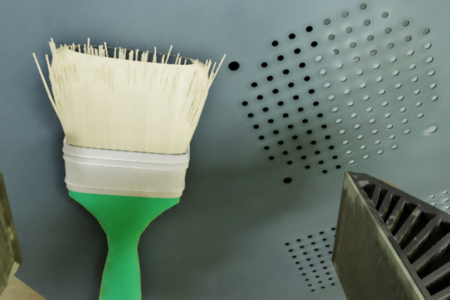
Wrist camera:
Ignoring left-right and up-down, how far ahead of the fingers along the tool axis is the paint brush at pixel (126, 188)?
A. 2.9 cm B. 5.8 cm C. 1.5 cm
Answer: B. 5.8 cm
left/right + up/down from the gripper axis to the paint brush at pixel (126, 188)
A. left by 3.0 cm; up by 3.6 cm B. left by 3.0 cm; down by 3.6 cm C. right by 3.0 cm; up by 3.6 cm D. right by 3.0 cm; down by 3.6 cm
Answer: B. left by 3.0 cm; down by 3.6 cm
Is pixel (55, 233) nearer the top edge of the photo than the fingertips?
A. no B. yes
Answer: A. no
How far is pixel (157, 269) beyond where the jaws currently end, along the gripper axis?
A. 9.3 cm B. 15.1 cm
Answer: A. 9.3 cm
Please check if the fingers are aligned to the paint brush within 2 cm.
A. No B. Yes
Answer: A. No
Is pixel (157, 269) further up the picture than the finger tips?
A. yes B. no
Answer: B. no
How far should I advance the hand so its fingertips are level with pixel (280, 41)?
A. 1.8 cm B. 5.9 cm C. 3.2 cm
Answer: B. 5.9 cm
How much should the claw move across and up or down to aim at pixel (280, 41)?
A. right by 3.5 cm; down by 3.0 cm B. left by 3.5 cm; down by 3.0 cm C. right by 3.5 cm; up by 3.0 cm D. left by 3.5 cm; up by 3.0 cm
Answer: C. right by 3.5 cm; up by 3.0 cm
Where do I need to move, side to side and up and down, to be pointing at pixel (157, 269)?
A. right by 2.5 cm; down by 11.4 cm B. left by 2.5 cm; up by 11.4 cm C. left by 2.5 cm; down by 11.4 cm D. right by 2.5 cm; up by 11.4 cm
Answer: C. left by 2.5 cm; down by 11.4 cm
